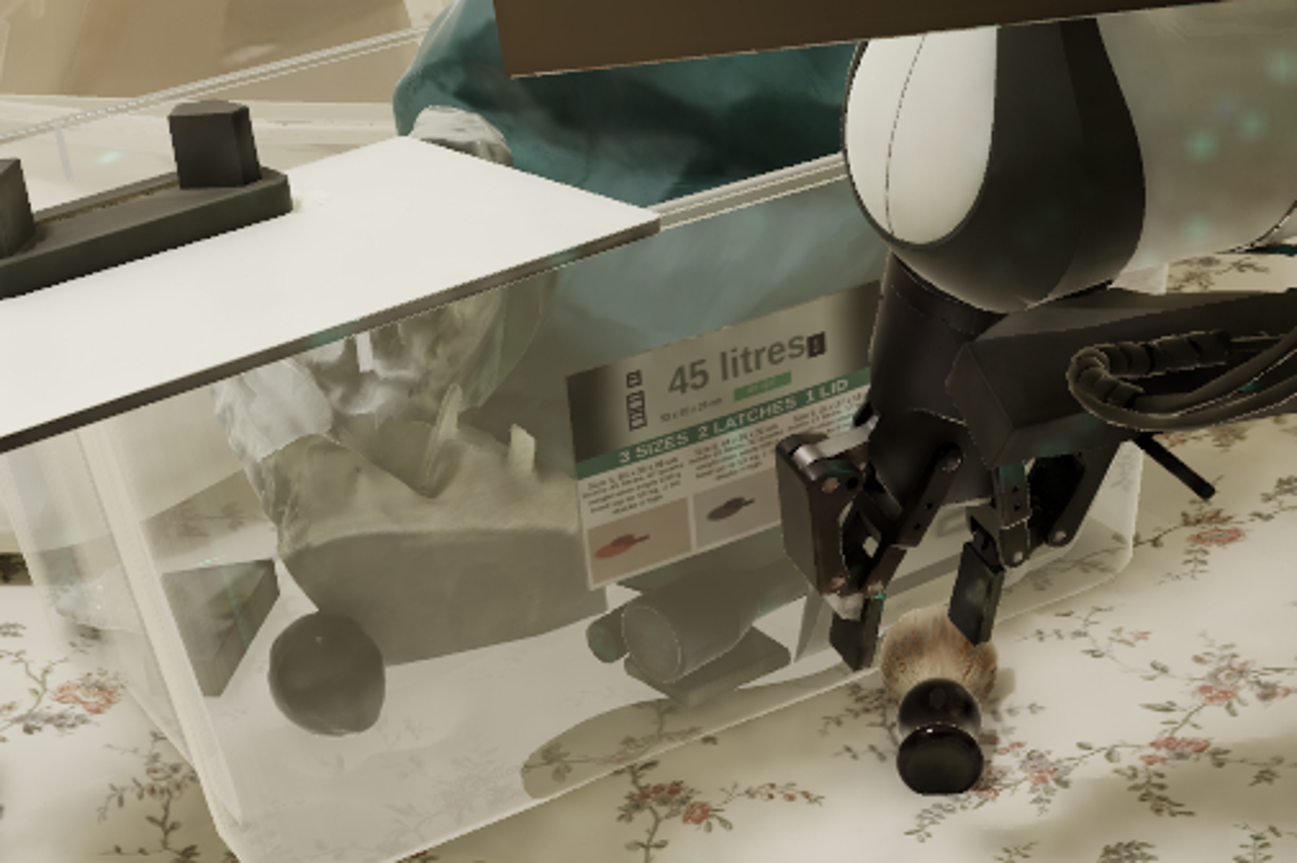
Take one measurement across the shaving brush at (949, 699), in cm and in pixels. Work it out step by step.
Actual size ≈ 4.3 cm
Edge pixels: (889, 699), (986, 699)
Size in the image = 986 − 889 = 97 px
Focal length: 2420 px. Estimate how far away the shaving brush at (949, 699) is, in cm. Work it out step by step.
Distance from the camera = focal length × actual size / size in the image = 2420 × 4.3 / 97 = 107.3 cm
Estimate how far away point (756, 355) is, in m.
1.016
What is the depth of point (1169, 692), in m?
1.060
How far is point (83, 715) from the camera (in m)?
1.189
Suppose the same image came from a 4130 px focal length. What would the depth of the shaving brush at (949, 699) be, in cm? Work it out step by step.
Distance from the camera = focal length × actual size / size in the image = 4130 × 4.3 / 97 = 183.1 cm
